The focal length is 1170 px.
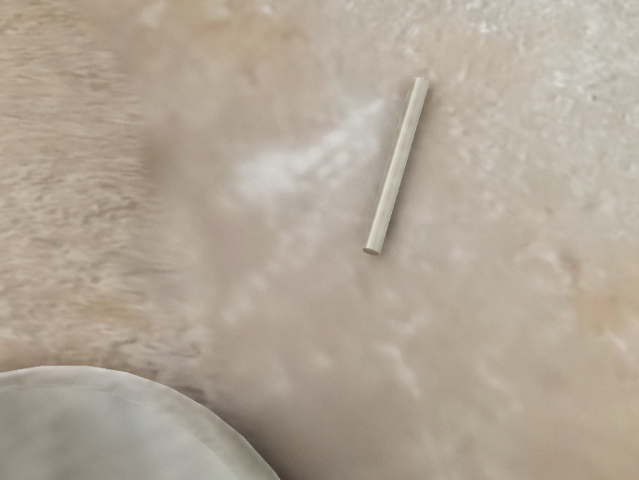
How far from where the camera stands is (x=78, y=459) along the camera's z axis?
21.9 centimetres

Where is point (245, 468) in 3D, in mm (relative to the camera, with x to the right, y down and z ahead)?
(-14, 43, 220)

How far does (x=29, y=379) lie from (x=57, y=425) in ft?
0.043

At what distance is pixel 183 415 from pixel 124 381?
0.047 ft

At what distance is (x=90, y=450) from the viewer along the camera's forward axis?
21.9 centimetres

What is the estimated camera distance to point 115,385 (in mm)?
227

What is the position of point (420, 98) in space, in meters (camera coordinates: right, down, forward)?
(0.023, -0.033, 0.271)

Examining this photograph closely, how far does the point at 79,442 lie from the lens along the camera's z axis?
8.66 inches

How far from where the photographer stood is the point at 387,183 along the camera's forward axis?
26.5cm

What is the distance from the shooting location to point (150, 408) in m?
0.222

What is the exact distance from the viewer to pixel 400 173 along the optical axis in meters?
0.266

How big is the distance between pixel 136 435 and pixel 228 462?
18 millimetres

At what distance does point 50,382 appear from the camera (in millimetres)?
226
